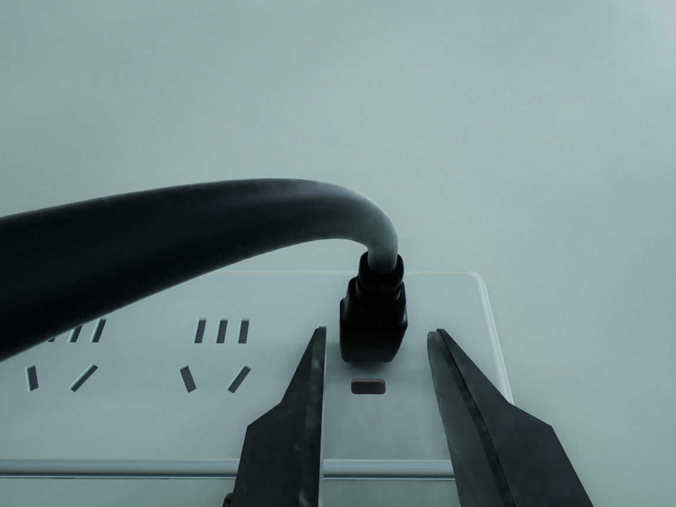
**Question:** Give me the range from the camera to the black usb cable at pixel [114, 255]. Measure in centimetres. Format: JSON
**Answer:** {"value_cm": 1.8}

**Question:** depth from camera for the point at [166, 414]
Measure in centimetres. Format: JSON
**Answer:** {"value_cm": 10.6}

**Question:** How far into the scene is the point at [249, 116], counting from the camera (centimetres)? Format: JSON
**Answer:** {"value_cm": 18.5}

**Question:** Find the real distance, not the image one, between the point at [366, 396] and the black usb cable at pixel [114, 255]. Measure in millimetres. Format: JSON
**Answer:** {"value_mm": 100}

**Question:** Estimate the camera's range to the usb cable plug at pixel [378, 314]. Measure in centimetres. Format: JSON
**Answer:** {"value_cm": 8.9}

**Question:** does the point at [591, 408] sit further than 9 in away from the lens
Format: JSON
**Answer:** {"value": false}

